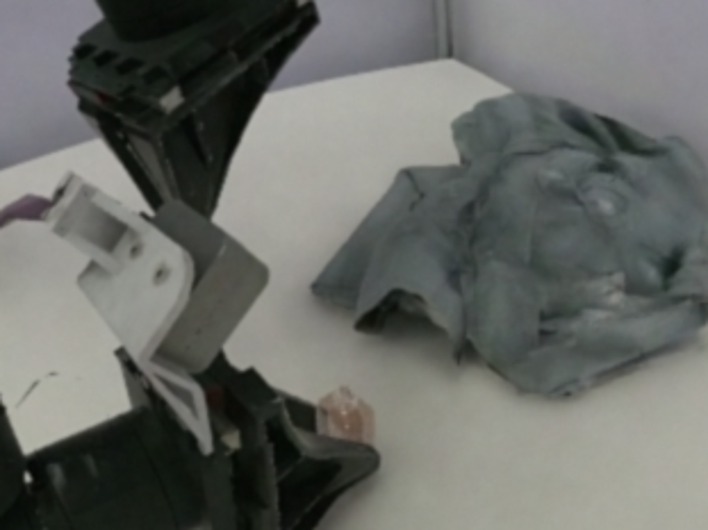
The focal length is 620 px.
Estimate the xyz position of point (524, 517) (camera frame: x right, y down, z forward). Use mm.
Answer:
(92, 124, 294)

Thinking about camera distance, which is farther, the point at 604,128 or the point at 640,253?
the point at 604,128

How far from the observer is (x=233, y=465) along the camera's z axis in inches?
8.92

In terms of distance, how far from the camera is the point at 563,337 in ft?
1.251

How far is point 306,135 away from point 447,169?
0.180 metres

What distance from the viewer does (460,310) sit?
353 millimetres

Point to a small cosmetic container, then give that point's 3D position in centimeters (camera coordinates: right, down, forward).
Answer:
[342, 417], at (-0.4, 7.1, 28.5)

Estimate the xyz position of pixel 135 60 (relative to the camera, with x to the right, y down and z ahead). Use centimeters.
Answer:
(-8.0, -8.1, 22.0)

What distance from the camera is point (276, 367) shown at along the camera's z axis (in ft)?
1.264

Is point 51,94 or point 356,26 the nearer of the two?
point 51,94

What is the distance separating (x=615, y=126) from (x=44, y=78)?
658 millimetres

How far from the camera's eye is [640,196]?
0.406m

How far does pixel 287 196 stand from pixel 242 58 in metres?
0.315

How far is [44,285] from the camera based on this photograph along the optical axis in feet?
1.546

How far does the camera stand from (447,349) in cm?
39.5

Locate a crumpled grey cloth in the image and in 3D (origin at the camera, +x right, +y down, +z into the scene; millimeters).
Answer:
[567,271], at (136, 1, 382)

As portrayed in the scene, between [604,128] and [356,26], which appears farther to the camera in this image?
[356,26]

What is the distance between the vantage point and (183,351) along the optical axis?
174 mm

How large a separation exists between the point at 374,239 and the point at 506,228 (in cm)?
12.8
